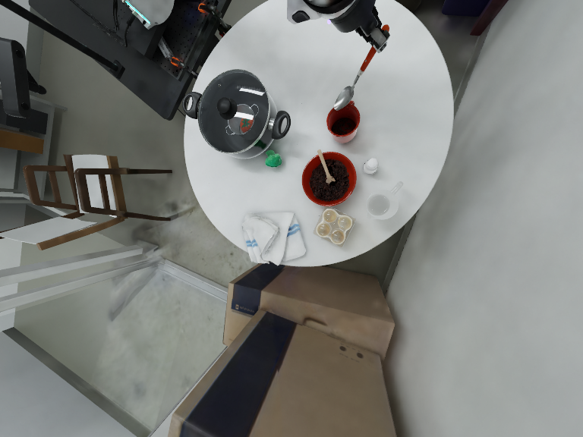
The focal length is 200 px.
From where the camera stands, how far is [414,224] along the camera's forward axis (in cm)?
116.1

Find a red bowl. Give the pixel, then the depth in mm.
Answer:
(344, 158), 590 mm

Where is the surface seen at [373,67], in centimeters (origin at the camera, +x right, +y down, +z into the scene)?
(24.6, -45.2, 60.1)

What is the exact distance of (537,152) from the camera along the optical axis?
48.5 cm

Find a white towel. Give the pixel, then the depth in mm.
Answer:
(278, 232), 698 mm

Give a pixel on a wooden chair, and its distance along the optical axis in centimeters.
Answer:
(99,188), 146.3 centimeters

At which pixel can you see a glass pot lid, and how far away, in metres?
(245, 112), 0.583 metres

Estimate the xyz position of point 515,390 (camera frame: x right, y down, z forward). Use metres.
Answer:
(0.403, 0.309, 0.362)

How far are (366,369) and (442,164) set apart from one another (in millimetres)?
741

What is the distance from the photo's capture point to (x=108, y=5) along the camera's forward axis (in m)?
0.891

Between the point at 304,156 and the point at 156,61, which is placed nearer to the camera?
the point at 304,156

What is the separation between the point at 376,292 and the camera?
3.580ft

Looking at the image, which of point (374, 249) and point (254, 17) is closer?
point (254, 17)

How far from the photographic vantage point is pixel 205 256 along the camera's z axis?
1.716 meters

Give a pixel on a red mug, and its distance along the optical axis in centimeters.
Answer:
(346, 111), 59.0 centimeters

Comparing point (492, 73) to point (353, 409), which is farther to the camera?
point (492, 73)

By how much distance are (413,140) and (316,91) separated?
0.335 m

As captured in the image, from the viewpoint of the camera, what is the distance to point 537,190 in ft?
1.486

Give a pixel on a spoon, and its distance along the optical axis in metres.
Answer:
(346,93), 0.536 metres

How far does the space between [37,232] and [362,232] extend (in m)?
1.832

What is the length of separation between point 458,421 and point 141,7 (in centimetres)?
147.6

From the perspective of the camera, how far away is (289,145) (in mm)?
685

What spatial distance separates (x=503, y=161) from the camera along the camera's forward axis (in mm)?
593
